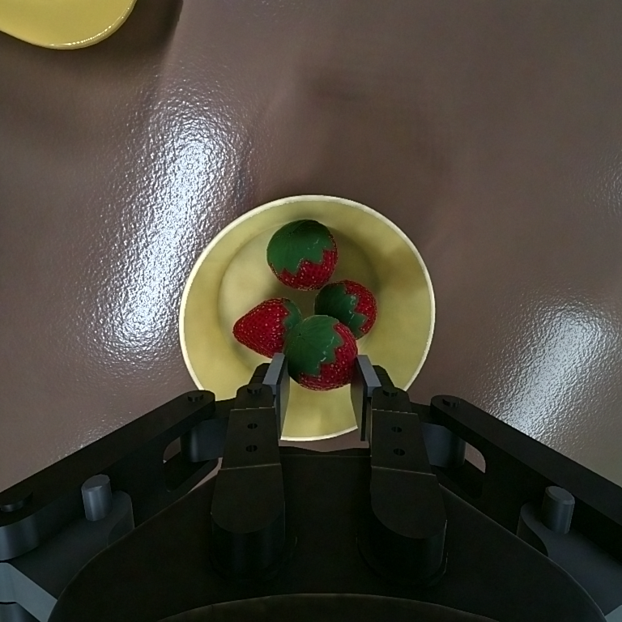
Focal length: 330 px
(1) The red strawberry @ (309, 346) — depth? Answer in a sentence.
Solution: The red strawberry @ (309, 346) sits about 14.0 cm away.
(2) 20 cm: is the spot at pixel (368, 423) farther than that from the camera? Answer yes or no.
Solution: no
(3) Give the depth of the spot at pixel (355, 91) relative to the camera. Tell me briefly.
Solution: 17.0 cm or so.
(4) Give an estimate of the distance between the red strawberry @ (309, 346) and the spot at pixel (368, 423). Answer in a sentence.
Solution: I'd say 4.0 cm.
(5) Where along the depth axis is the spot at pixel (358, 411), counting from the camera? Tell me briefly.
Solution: Roughly 13.0 cm from the viewpoint.
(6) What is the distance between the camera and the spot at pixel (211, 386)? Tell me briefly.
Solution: Estimated at 15.7 cm.
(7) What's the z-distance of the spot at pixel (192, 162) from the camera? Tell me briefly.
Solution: Depth: 16.7 cm.
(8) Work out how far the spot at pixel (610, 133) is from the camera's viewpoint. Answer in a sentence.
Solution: I'd say 19.9 cm.
